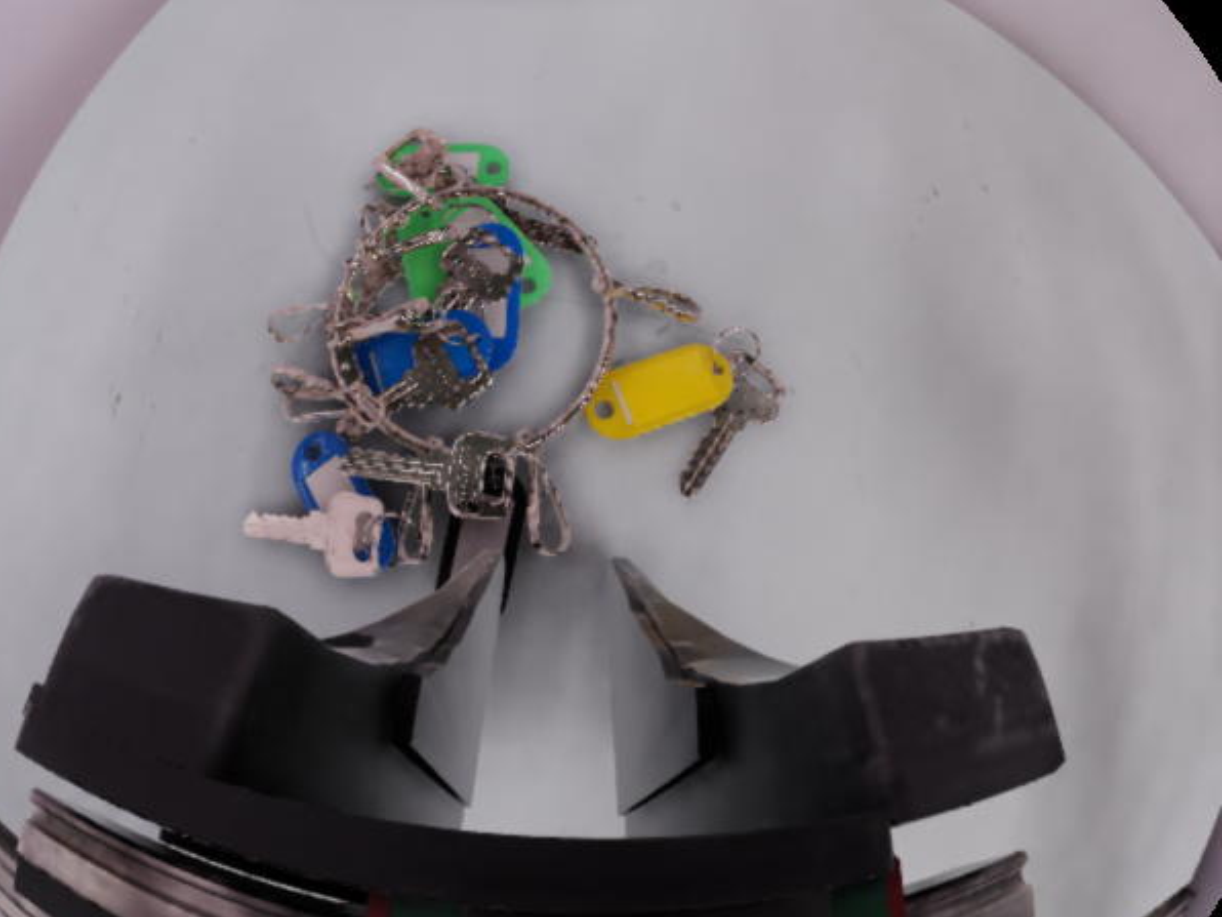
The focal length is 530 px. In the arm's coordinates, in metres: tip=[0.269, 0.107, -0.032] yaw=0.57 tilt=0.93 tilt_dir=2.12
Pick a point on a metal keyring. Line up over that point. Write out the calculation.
Metal keyring: at (347, 357)
Going straight down, the gripper lands at: (556, 549)
Gap right in the image ≈ -0.064 m
Gap up in the image ≈ 0.052 m
Image right, in the arm's axes = (cos(yaw), sin(yaw)) = (cos(0.57), sin(0.57)) = (0.842, 0.540)
Image up, in the arm's axes = (-sin(yaw), cos(yaw)) = (-0.540, 0.842)
Move = gap right × image right + gap up × image up = -0.064 × (0.842, 0.540) + 0.052 × (-0.540, 0.842) = (-0.082, 0.009) m
Goal = tip + move = (0.269, 0.107) + (-0.082, 0.009) = (0.187, 0.116) m
Distance to move = √((-0.082)² + 0.009²) = 0.082 m
Lined up before the move (within 0.02 m)? 0.082 ≥ 0.02, so no
